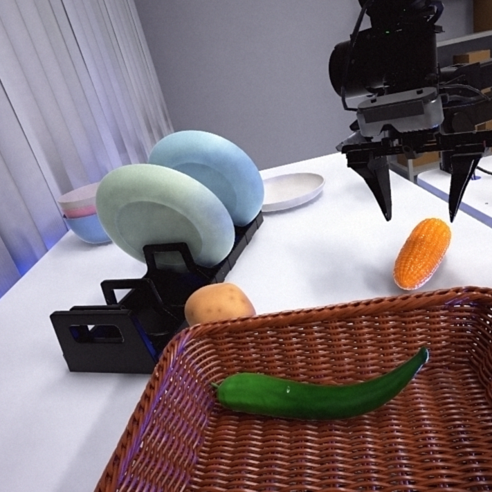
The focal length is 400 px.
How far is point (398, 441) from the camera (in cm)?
27.8
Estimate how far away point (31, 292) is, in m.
0.676
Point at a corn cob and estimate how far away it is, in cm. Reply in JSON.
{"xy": [420, 259], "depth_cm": 45.2}
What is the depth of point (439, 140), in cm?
42.7
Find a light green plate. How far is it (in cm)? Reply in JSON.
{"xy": [144, 200], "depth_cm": 48.8}
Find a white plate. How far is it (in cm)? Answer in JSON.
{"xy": [294, 190], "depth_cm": 88.7}
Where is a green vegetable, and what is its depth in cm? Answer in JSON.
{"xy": [365, 394], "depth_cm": 28.8}
